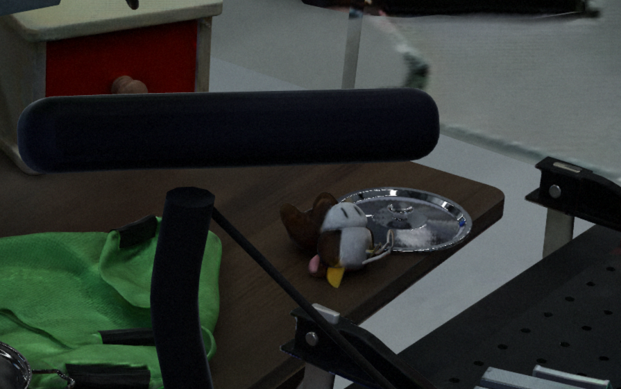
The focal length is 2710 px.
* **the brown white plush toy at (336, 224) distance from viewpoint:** 1.75m
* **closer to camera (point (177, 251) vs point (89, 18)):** point (177, 251)
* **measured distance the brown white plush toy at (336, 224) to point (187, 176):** 0.16m
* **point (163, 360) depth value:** 1.09m
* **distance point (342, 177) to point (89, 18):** 0.21m
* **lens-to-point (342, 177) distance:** 1.89m
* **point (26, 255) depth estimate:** 1.73m
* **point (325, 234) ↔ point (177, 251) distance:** 0.68m
